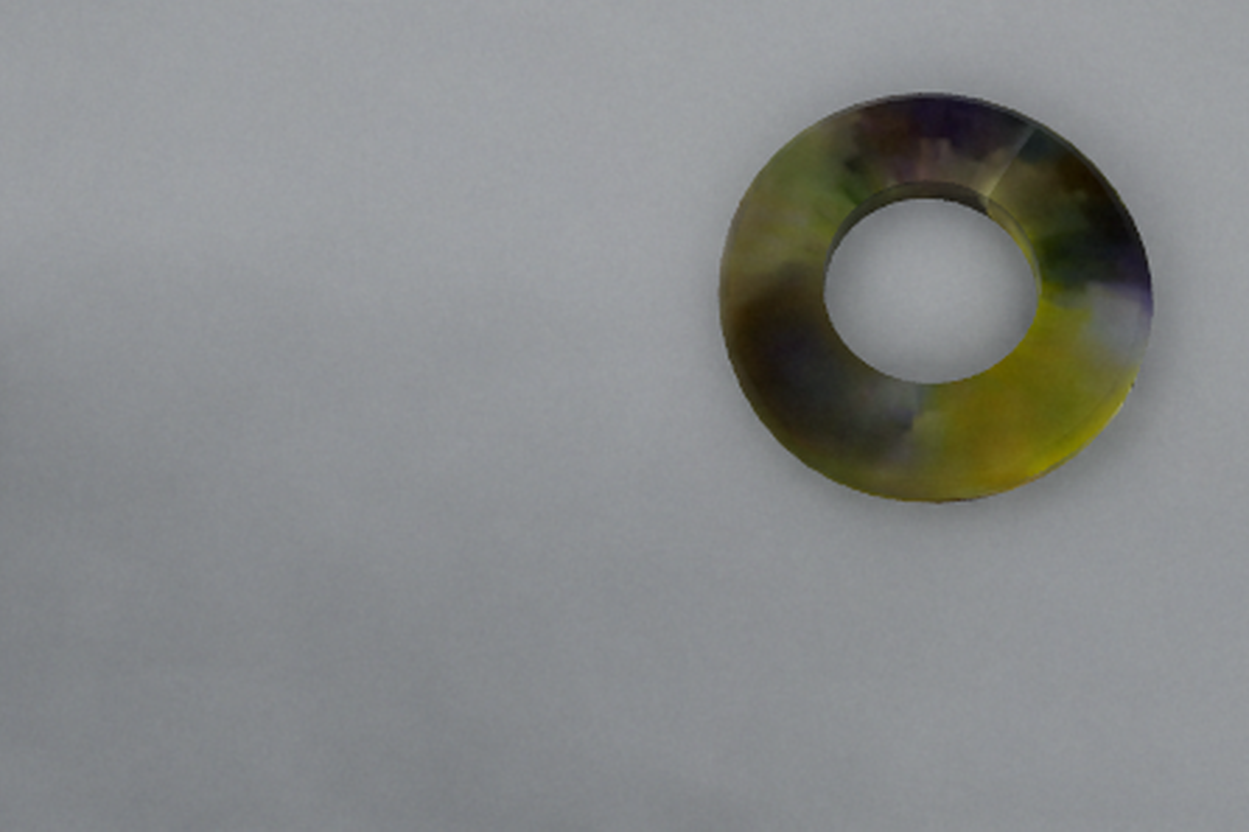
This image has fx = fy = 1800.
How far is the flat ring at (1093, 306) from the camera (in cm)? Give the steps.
Real size ≈ 3.6 cm
Opposite edges: (725, 349), (1142, 245)
Size in pixels = √((1142 - 725)² + (349 - 245)²) = 430 px
Depth = focal length · real size / size in pixels = 1800 · 3.6 / 430 = 15.1 cm
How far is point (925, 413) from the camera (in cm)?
14.7
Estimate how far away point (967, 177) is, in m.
0.153
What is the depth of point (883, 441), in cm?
14.7
